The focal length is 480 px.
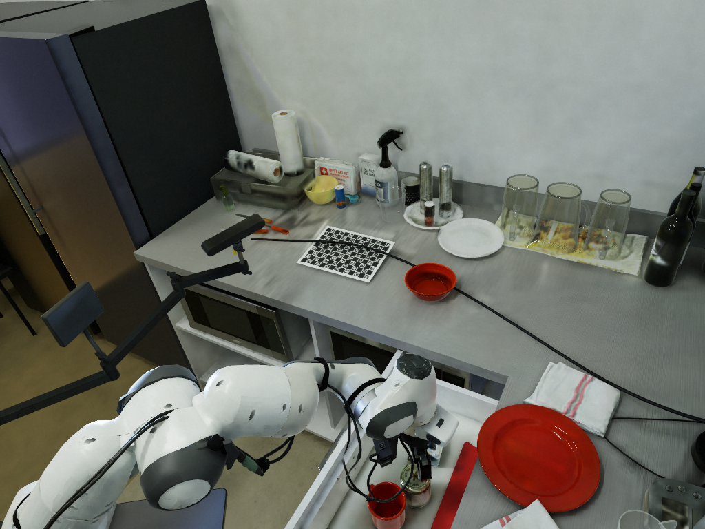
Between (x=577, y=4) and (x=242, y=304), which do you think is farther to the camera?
(x=242, y=304)

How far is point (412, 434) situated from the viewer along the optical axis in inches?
39.26

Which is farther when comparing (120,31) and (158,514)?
(120,31)

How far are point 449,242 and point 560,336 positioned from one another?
54.0 cm

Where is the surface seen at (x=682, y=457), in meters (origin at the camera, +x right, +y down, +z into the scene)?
(0.721, 0.422, 1.052)

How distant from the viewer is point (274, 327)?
70.30 inches

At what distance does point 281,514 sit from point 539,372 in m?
1.28

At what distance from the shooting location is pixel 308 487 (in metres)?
2.05

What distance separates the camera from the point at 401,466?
1289 millimetres

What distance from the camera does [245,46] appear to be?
81.68 inches

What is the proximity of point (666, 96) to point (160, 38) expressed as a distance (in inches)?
68.82

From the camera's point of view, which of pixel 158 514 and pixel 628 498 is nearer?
pixel 628 498

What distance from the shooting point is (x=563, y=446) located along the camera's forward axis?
43.18 inches

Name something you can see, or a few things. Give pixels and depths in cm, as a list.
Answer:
- white tea towel (595, 401): 115.8 cm
- grey rectangular container (292, 192): 199.1 cm
- white plate (466, 238): 176.5 cm
- red plate (540, 463): 106.9 cm

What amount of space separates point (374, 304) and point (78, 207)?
4.426 feet

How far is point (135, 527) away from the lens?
1161 mm

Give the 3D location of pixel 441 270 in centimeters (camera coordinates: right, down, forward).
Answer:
(29.3, 1.9, 158.1)

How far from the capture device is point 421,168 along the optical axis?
1.80 meters
